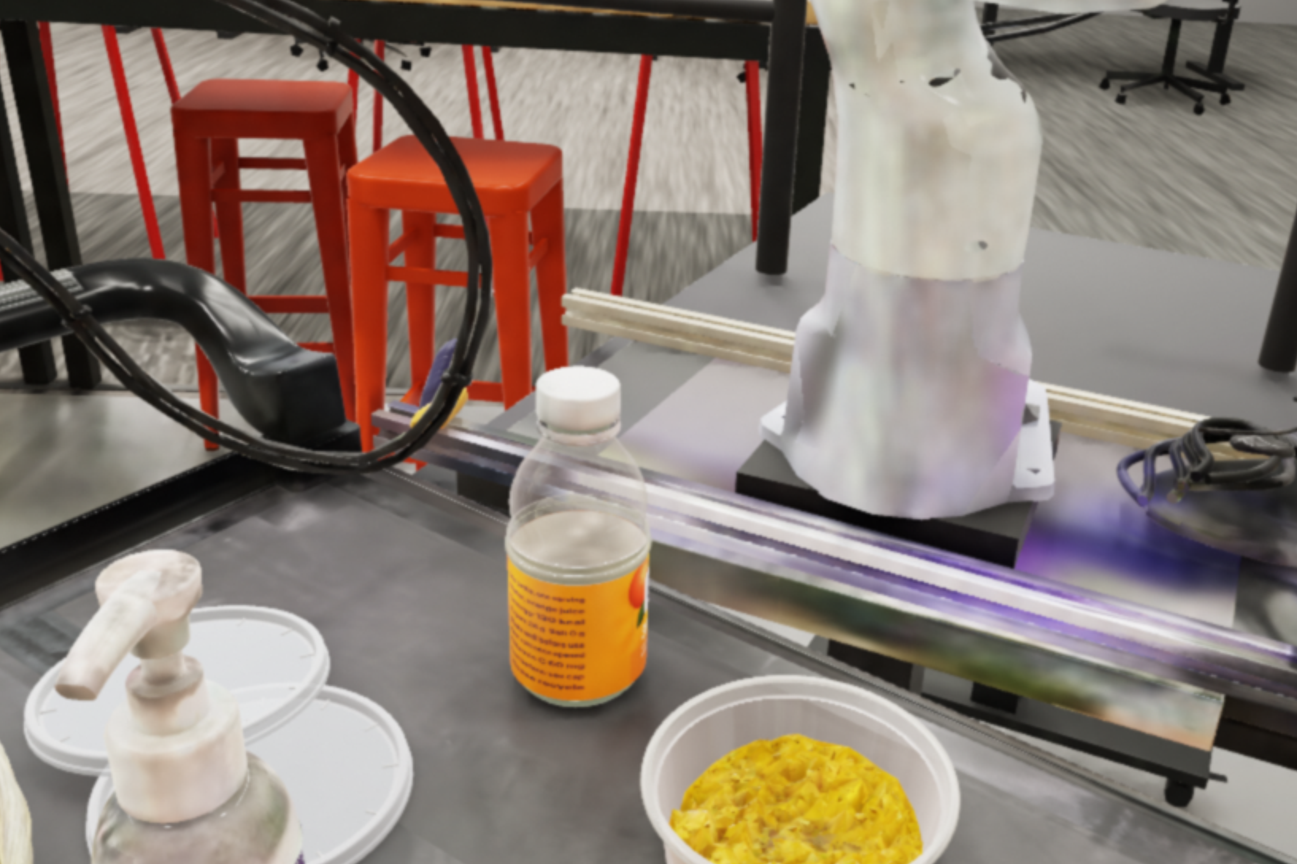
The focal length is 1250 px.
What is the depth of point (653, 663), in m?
0.588
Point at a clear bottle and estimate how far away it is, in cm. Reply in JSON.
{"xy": [594, 485], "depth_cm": 51.2}
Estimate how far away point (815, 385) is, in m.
0.735
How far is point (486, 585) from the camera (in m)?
0.637
